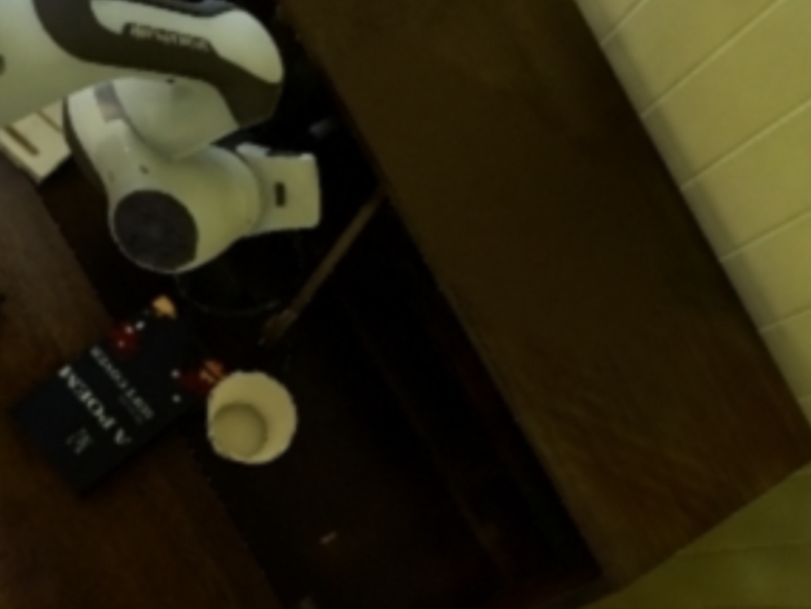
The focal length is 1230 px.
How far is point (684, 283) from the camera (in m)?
1.203
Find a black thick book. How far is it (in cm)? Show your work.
Pixel: (146, 351)
Edge pixels: (85, 352), (156, 443)
Span in the image = sqrt((156 - 85)^2 + (443 - 352)^2) = 115 px
Real span ≈ 11.3 cm
Depth = focal length * real span / span in the image = 1230 * 11.3 / 115 = 120.9 cm
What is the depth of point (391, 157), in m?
1.114
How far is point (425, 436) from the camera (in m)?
1.354
